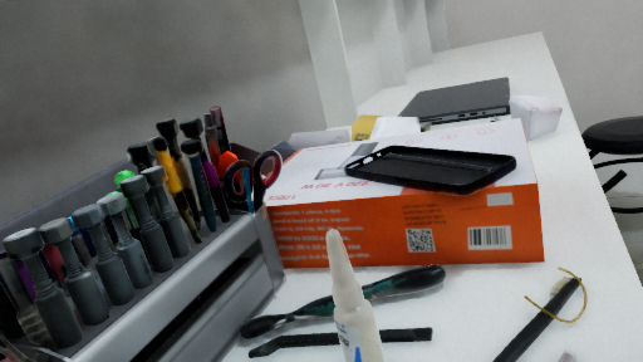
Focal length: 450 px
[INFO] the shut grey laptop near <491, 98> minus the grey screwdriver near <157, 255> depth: 24.7 inches.
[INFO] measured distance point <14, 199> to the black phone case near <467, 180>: 17.6 inches.
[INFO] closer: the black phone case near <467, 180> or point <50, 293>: Point <50, 293>.
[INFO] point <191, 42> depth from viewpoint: 28.1 inches.
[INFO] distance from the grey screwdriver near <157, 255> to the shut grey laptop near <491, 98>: 32.3 inches.
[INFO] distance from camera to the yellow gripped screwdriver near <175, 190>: 13.6 inches.
